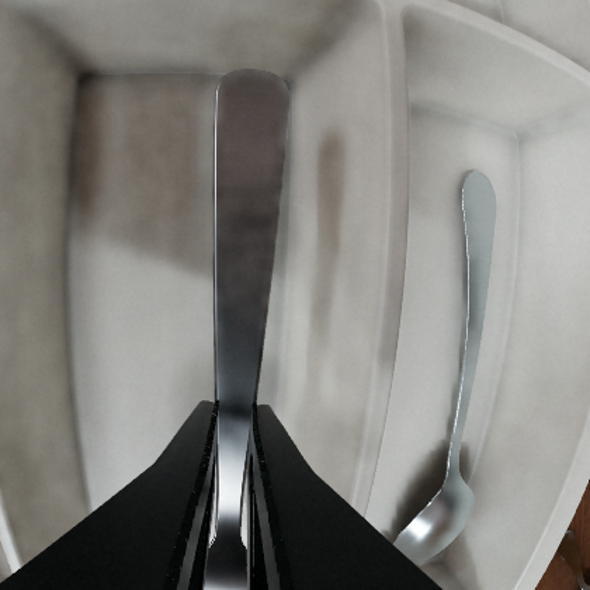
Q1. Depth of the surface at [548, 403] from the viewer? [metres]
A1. about 0.139 metres

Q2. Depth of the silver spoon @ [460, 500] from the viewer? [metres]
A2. about 0.148 metres

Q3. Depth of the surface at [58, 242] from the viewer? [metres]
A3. about 0.109 metres

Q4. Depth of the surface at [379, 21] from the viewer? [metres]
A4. about 0.085 metres

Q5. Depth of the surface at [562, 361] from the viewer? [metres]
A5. about 0.135 metres

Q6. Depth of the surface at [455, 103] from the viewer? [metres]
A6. about 0.135 metres

